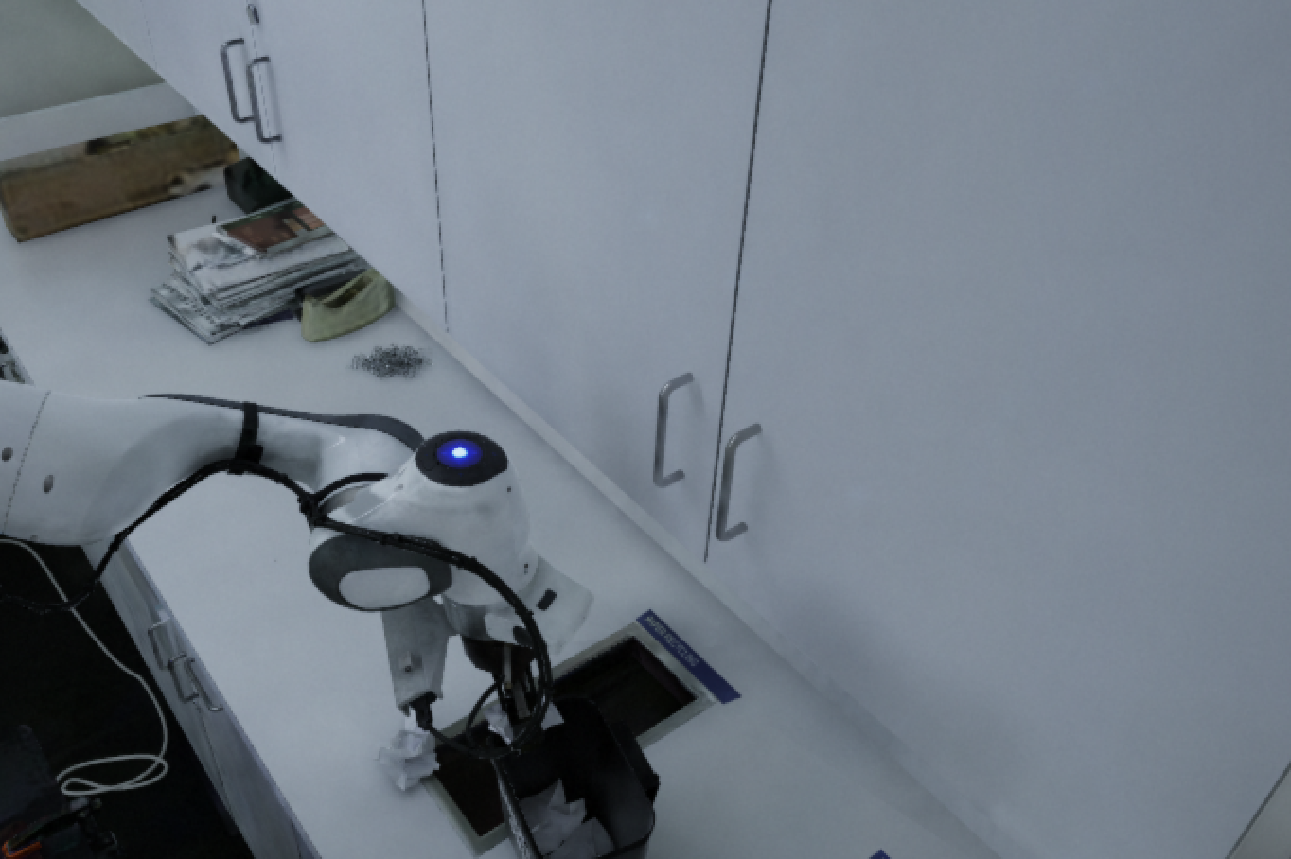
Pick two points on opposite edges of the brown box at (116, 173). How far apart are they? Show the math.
Actual span ≈ 15.0 cm
Endpoints: (105, 136), (127, 211)
Apparent span = sqrt((127 - 105)^2 + (211 - 136)^2) = 78 px
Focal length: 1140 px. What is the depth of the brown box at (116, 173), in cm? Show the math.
Depth = focal length * actual span / apparent span = 1140 * 15.0 / 78 = 219.2 cm
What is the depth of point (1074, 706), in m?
0.676
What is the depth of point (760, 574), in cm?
89.7
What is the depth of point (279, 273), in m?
2.008
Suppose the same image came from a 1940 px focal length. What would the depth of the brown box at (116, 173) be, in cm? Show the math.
Depth = focal length * actual span / apparent span = 1940 * 15.0 / 78 = 373.1 cm
